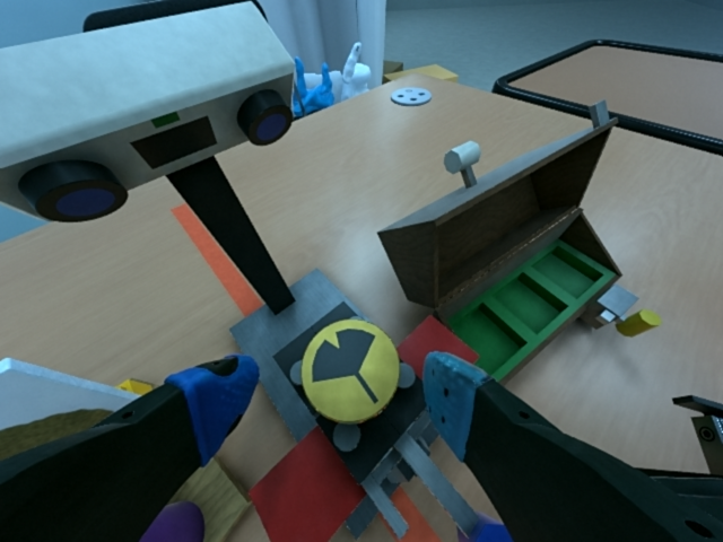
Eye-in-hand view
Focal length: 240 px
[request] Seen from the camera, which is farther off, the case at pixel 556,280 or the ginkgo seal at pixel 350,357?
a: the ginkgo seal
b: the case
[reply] b
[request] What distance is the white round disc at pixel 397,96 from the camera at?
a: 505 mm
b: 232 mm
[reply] a
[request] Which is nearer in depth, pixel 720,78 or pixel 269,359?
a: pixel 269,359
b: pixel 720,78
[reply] a
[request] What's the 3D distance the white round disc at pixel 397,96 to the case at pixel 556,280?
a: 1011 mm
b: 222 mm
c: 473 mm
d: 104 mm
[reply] c
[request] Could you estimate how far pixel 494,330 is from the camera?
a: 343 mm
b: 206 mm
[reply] b
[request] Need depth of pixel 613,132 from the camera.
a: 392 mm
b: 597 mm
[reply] a
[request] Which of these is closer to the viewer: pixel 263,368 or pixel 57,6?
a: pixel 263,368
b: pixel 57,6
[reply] a
